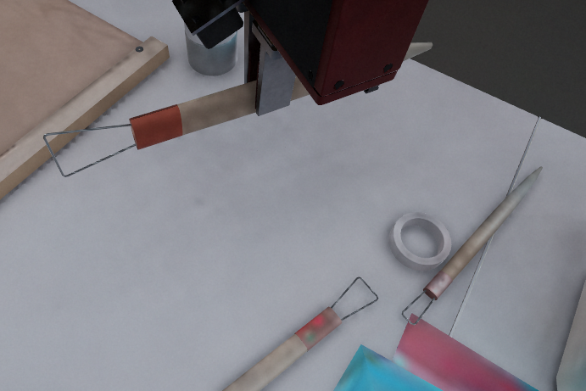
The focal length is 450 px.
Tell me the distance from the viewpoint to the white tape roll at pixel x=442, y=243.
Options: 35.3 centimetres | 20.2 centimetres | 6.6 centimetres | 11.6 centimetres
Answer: 35.3 centimetres
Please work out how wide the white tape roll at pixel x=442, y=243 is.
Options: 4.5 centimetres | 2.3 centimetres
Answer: 4.5 centimetres
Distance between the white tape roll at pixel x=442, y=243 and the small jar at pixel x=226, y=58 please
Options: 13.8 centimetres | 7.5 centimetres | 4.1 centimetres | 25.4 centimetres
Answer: 25.4 centimetres
